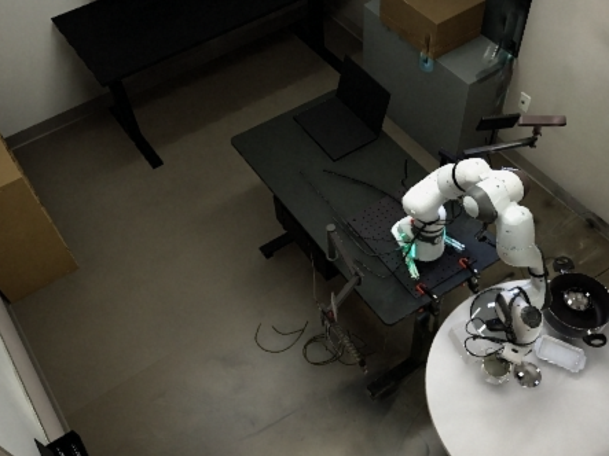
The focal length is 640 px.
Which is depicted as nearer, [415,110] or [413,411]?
[413,411]

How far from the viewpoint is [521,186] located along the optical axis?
1.879m

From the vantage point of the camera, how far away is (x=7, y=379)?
2419mm

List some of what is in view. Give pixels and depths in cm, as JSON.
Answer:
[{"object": "white rectangular dish", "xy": [578, 361], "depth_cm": 228.2}, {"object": "black cooking pot", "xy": [554, 315], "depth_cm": 240.1}, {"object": "box", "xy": [414, 43], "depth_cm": 344.5}]

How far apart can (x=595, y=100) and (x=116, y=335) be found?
2657mm

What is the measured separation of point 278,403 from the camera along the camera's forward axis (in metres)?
3.031

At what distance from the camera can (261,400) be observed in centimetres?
304.5

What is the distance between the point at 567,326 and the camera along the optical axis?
2.267 m

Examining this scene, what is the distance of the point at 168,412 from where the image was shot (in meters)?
3.042

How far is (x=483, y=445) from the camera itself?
7.018ft

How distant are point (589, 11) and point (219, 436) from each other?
8.393ft

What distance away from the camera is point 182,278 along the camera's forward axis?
349.3 centimetres

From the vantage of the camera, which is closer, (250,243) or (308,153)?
(308,153)

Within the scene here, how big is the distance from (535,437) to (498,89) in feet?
6.535

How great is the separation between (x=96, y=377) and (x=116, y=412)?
22.4 cm

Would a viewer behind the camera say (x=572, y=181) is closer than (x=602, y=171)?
No

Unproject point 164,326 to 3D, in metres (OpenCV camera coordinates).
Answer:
(-0.718, 0.504, 3.323)

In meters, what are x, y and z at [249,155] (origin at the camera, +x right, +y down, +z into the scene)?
(-0.245, -0.323, 2.888)
